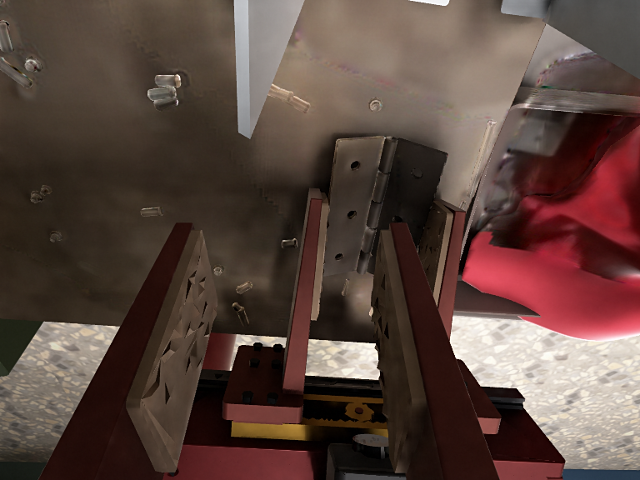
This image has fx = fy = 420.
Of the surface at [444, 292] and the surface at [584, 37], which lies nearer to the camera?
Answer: the surface at [584, 37]
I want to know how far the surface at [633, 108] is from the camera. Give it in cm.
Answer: roughly 23.7 cm
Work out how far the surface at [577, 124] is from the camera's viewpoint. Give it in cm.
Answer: roughly 27.1 cm
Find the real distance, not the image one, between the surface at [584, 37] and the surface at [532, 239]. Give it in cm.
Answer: roughly 24.1 cm
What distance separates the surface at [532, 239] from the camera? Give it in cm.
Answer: roughly 30.7 cm
